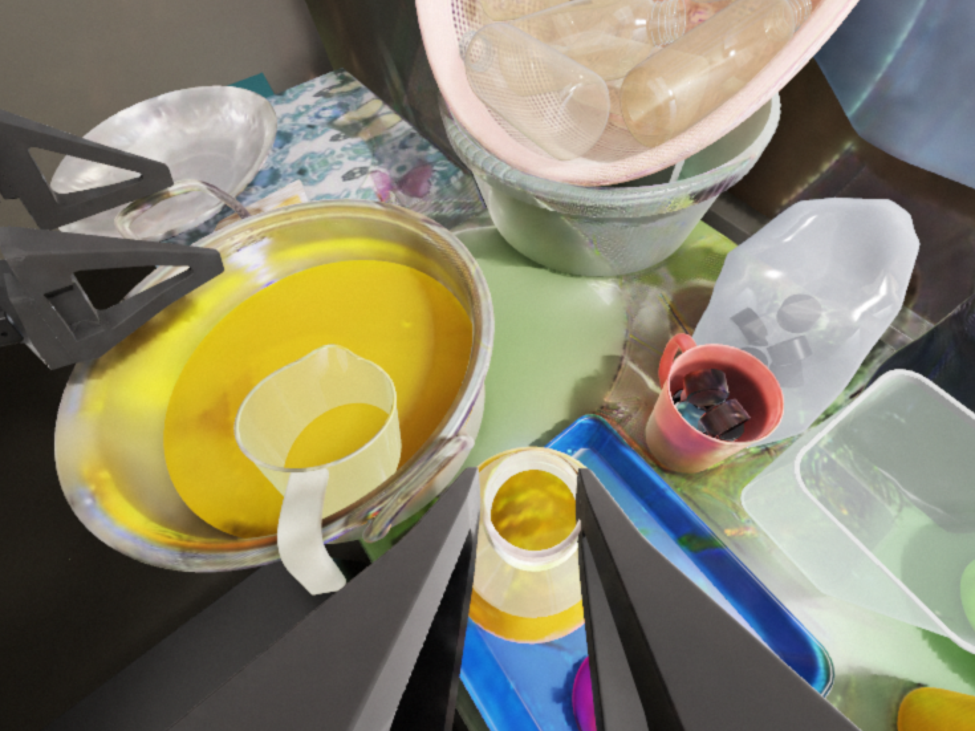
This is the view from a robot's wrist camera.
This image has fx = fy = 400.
[INFO] fingertip-to-clear plastic measuring cup at (273, 407) lateral offset: 6.8 in to the left.
[INFO] the clear square plastic container at (914, 504) position wrt fingertips: 11.7 in to the right; 6.6 in down; 5.9 in forward.
[INFO] fingers to the clear plastic measuring cup at (273, 407) forward along the gripper's pointing direction: 5.7 in.
[INFO] jaw tip to the clear empty plastic bottle at (528, 101) distance: 11.5 in.
